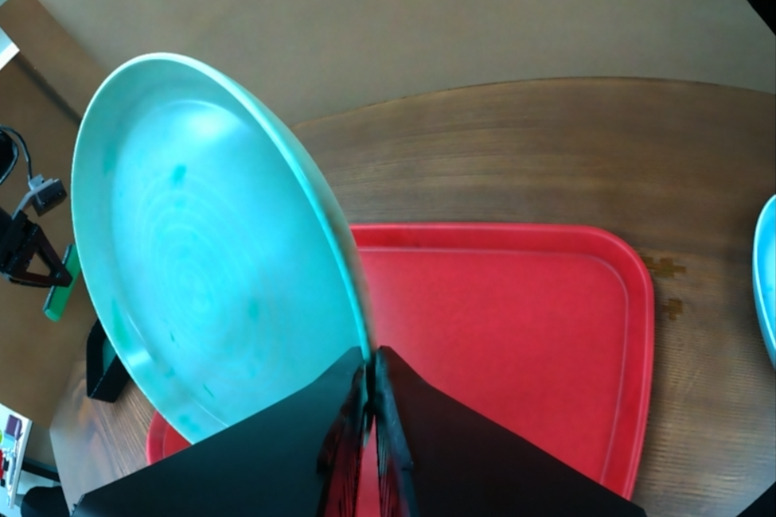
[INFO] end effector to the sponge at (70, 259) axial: 209 millimetres
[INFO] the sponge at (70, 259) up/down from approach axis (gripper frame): 35 millimetres down
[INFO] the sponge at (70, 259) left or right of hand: left
